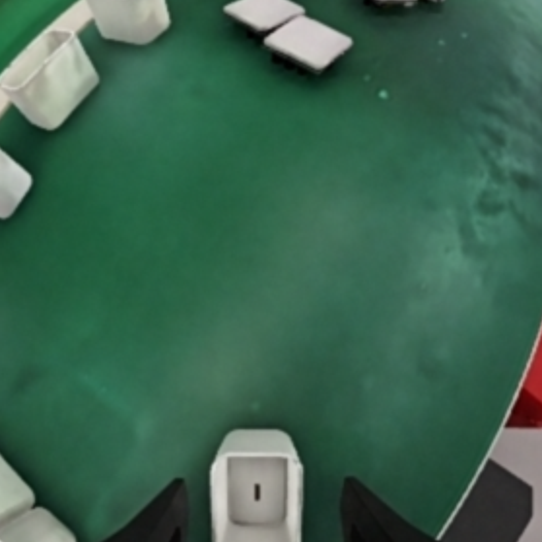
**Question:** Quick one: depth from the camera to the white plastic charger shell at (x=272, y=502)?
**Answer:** Roughly 12.8 cm.

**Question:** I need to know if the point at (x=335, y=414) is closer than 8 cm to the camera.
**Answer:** No

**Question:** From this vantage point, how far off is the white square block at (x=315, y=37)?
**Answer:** About 17.2 cm from the camera.

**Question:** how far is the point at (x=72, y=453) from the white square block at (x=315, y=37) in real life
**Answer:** Just about 24.6 cm.

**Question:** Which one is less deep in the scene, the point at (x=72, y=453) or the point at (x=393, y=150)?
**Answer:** It looks like the point at (x=72, y=453) is nearer.

